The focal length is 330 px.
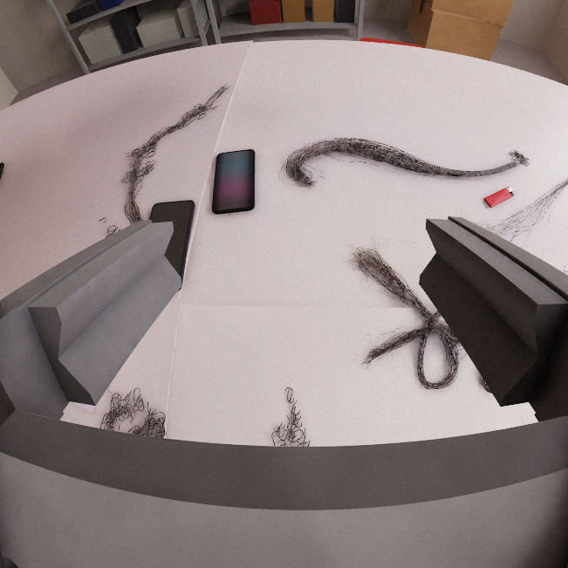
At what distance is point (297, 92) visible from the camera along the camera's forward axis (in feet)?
2.108

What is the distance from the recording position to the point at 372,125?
589mm

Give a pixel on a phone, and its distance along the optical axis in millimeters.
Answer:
(232, 189), 542 millimeters

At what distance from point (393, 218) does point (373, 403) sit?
28.6 centimetres

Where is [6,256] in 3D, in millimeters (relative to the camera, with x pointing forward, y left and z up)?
(553, 603, 65)

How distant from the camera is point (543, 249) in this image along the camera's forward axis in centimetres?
46.4

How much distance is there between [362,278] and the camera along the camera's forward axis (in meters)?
0.472

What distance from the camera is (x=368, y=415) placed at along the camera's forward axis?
1.281 feet

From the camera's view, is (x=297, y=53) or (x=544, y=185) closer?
(x=544, y=185)

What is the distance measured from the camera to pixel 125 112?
26.42 inches

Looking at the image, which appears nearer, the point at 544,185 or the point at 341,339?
the point at 341,339

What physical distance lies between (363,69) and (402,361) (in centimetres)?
66.6

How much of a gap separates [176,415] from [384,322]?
1.009 feet

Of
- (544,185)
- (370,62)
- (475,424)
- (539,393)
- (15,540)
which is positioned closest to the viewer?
(15,540)

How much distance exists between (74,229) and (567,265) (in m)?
0.918

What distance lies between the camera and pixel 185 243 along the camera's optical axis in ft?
1.639

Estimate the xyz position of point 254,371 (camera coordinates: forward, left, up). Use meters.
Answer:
(0.425, 0.039, -0.113)

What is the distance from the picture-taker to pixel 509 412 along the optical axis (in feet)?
1.205
